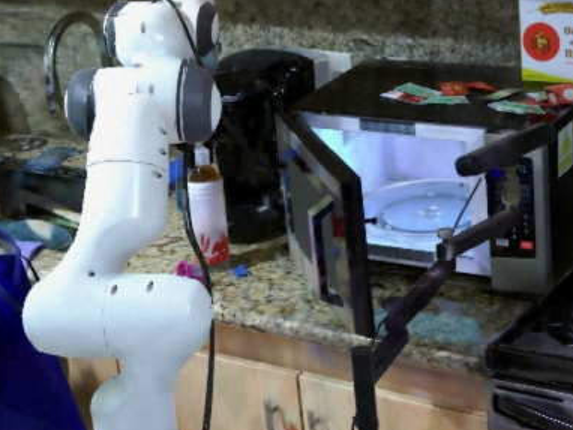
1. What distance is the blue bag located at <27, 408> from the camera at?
approx. 2.74 m
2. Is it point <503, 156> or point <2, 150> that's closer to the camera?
point <503, 156>
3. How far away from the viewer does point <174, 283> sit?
approx. 2.09 m
